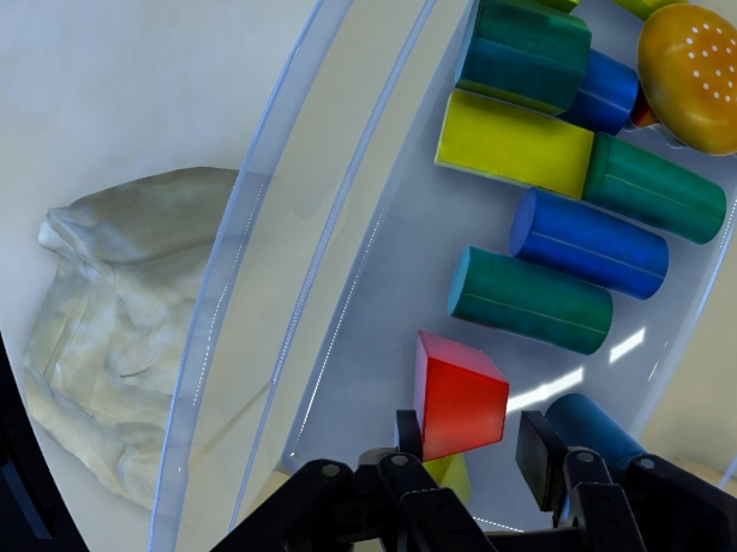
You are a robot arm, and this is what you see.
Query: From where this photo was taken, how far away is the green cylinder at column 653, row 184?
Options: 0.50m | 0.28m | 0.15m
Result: 0.15m
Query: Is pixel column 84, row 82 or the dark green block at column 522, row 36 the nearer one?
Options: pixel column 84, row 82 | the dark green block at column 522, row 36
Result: the dark green block at column 522, row 36
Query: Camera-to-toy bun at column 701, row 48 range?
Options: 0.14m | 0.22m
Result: 0.14m
